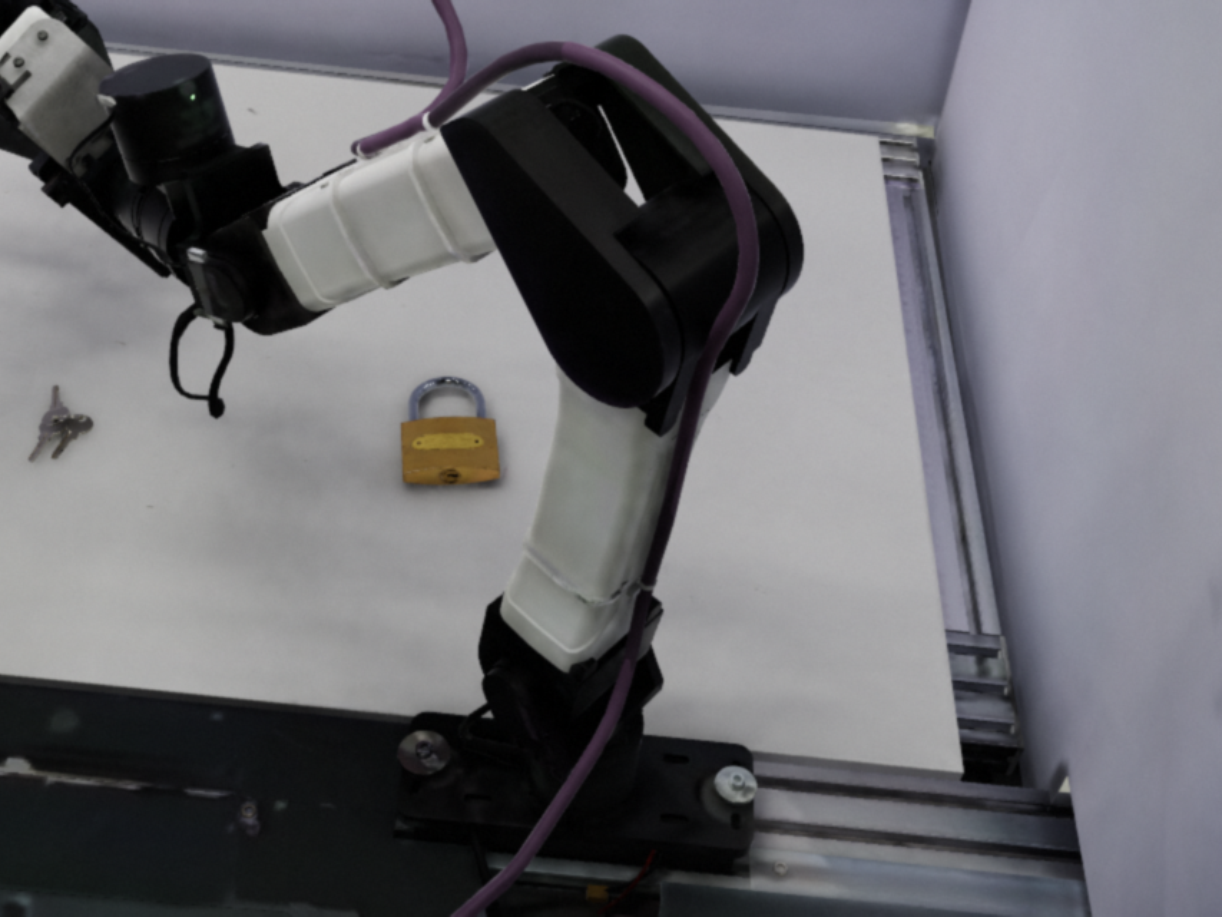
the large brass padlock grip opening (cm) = 6.6
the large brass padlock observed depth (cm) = 101.8
